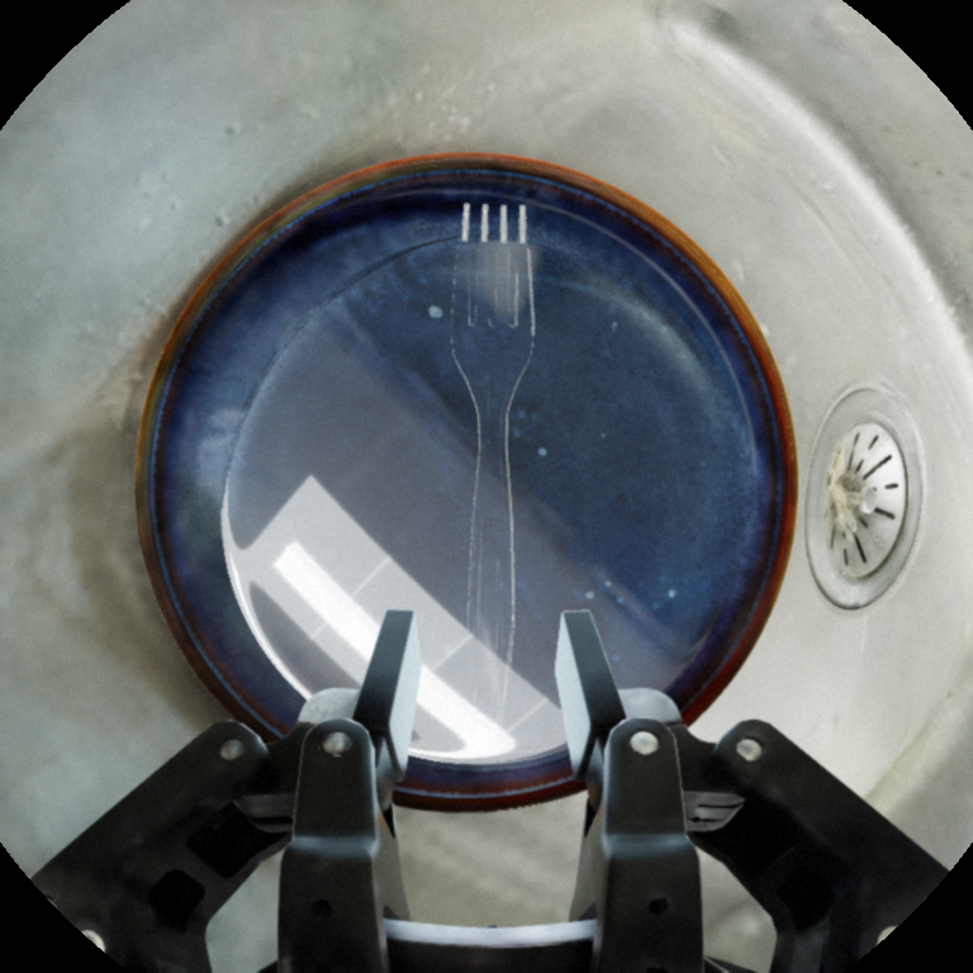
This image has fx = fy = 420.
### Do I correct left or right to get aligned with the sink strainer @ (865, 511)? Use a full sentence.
To center on the sink strainer @ (865, 511), the arm must translate right.

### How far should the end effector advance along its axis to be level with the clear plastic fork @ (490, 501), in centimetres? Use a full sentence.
Only counting the approach direction, the clear plastic fork @ (490, 501) is forward of the fingertip plane by 2.0cm.

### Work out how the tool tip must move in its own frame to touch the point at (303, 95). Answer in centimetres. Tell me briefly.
You'd move 5.0cm to the left, 14.9cm up and 1.5cm forward.

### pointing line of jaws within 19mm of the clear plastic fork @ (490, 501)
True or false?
false

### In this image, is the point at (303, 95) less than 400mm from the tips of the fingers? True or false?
true

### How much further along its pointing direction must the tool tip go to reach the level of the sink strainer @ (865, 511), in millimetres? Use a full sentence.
Counting only the direction the gripper points, the sink strainer @ (865, 511) is ahead of the jaw tips by 57mm.

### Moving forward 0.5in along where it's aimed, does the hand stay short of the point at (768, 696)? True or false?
true

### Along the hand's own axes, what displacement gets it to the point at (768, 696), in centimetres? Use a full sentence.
The gripper should go 13.7cm to the right, 7.5cm down and 2.6cm forward.

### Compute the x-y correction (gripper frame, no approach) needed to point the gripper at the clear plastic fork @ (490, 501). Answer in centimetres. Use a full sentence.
It's 0.1cm to the right and 3.1cm up in the gripper's frame.

